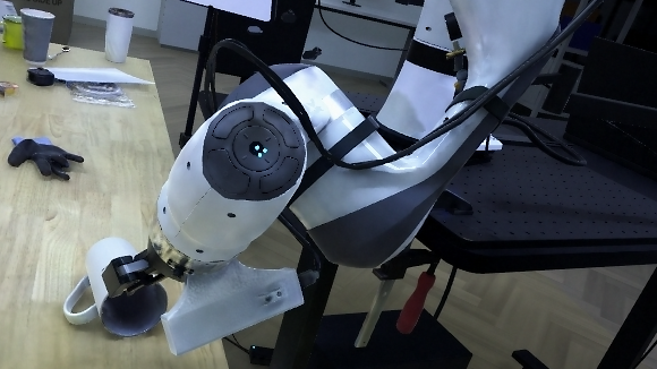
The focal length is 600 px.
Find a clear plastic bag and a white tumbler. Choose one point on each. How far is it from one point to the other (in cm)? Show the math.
Clear plastic bag: pixel (90, 94), depth ≈ 154.2 cm
White tumbler: pixel (116, 39), depth ≈ 189.3 cm
Offset in the image plane ≈ 25.4 cm
Depth offset = 189.3 − 154.2 = 35.1 cm
Straight-line distance = √(offset in the image plane² + depth offset²) = √(25.4² + 35.1²) = 43.3 cm
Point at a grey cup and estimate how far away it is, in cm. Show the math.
Location: (37, 46)
Edge pixels: (37, 10), (37, 65)
Size in pixels = 65 − 10 = 55 px
Real size ≈ 15.8 cm
Depth = focal length × real size / size in pixels = 600 × 15.8 / 55 = 172.4 cm
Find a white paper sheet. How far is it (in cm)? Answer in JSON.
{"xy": [112, 74], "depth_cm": 173.7}
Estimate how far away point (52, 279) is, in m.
0.811
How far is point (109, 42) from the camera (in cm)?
190.4
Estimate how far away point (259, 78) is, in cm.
46.9
